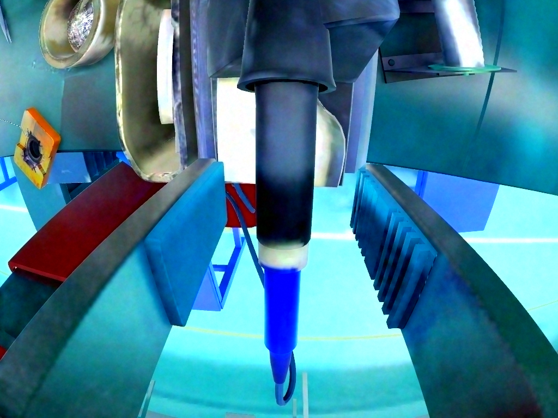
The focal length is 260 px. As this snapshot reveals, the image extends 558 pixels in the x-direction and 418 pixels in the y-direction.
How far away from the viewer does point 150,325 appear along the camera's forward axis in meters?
0.038

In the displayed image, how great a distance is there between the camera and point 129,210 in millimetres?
253

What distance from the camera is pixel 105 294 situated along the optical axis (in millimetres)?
27

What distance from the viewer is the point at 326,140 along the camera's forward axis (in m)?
0.130

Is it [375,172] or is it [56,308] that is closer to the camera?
[56,308]

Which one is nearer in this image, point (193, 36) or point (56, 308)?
point (56, 308)

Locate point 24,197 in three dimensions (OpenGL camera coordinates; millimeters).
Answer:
(-978, 45, -661)

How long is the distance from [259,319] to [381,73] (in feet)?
5.232

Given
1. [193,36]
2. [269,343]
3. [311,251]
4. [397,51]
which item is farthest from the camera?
[311,251]

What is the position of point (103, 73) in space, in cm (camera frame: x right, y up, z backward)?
(-18.3, 14.2, -20.4)

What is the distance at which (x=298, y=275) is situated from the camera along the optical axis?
90 millimetres

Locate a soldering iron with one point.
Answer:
[288,217]

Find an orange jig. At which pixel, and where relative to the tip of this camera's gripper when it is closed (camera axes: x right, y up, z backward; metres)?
(33,157), offset (-0.344, 0.067, -0.159)

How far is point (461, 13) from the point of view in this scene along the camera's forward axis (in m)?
0.113

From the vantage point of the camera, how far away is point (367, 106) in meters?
0.144

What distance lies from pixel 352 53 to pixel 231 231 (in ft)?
3.777

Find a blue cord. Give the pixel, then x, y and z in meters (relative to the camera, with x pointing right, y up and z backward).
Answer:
(232, 201), at (-0.046, 0.008, -0.257)

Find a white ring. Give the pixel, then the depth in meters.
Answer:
(164, 63), 0.120 meters

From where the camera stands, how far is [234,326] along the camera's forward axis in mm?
1610

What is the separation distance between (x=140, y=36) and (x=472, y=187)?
2.472ft

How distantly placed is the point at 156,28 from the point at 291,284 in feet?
0.671
